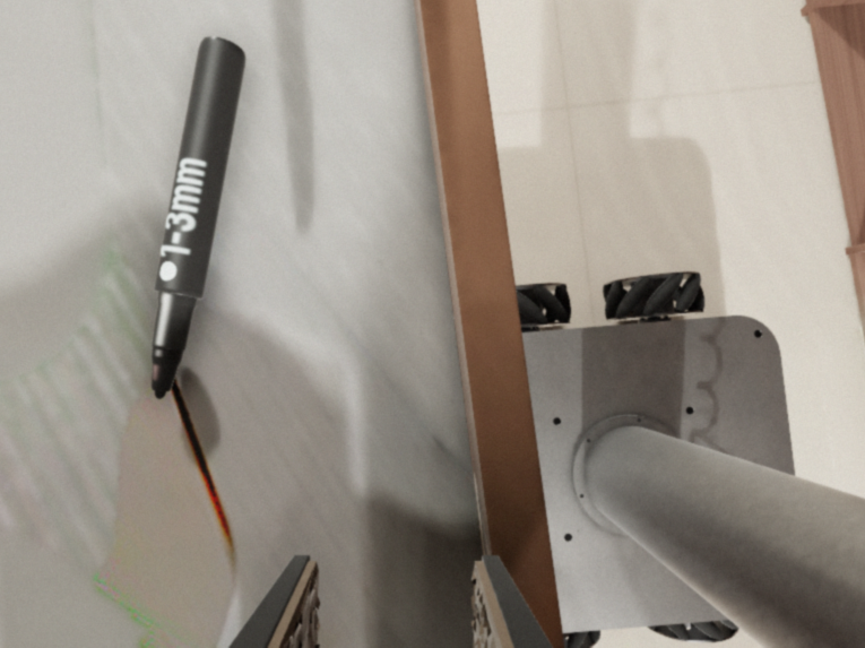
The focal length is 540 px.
[INFO] range to the black marker pen: 0.177 metres
[INFO] the black marker pen len: 0.122 metres
[INFO] camera depth of the brown wooden furniture at (x=495, y=474): 0.168 metres
